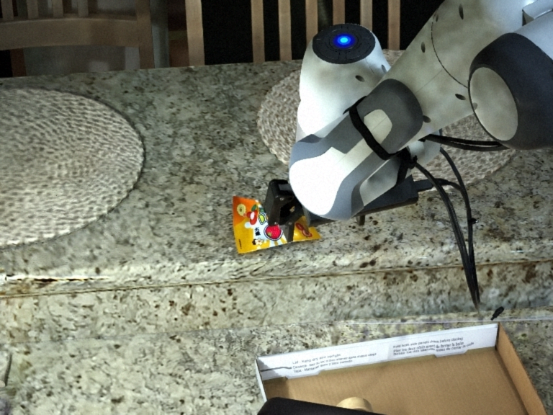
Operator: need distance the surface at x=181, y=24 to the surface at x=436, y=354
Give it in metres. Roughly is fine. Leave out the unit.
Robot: 1.6
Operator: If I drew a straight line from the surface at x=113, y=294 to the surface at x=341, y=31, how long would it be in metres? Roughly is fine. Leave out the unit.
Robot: 0.6
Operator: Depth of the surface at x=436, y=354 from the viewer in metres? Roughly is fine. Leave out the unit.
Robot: 2.3
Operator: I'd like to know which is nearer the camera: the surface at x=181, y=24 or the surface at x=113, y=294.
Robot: surface at x=113, y=294
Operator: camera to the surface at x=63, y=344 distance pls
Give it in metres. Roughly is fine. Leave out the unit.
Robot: 2.3
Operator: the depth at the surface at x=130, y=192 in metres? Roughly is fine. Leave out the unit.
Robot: 2.4
